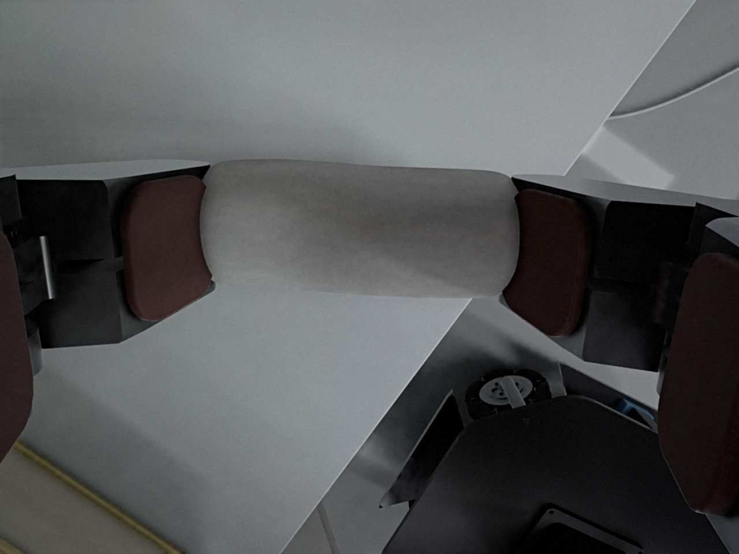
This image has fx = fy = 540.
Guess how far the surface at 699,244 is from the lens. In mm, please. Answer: 89 mm.
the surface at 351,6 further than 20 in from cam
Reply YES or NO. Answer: NO.
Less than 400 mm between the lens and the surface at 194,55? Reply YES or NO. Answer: YES.
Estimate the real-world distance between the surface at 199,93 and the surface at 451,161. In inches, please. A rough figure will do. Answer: 4 in.
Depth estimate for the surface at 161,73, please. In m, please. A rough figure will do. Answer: 0.19 m.
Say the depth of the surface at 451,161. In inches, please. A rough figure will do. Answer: 8 in.
